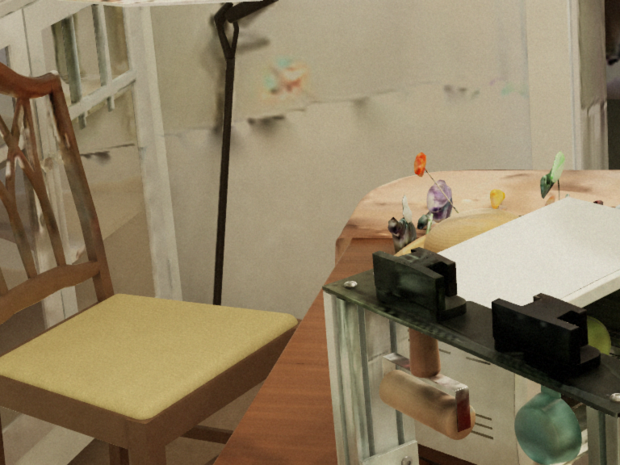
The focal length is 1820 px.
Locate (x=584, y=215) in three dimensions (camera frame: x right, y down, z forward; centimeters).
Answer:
(33.0, -2.0, 218.6)

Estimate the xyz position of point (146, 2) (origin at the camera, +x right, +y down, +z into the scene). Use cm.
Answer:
(-26.5, -37.2, 294.5)

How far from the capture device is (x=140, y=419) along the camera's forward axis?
3039 mm

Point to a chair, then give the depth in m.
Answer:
(125,394), 3.095 m

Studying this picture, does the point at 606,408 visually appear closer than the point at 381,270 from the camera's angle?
Yes

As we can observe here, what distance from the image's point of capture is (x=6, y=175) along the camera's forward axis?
3.376 m

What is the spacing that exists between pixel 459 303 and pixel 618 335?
1.599 feet

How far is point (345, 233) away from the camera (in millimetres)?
2764

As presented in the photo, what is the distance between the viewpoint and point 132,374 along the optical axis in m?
3.171

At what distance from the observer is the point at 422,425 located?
2.033 metres

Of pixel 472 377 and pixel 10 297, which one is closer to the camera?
pixel 472 377

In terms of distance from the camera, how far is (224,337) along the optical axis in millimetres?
3298

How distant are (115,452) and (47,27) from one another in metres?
0.870

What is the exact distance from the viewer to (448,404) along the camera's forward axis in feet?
5.862

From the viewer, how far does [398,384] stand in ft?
6.054

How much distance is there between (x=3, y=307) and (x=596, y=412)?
1.957 metres

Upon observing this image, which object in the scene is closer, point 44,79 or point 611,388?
point 611,388

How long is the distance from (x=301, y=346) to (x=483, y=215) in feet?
0.983
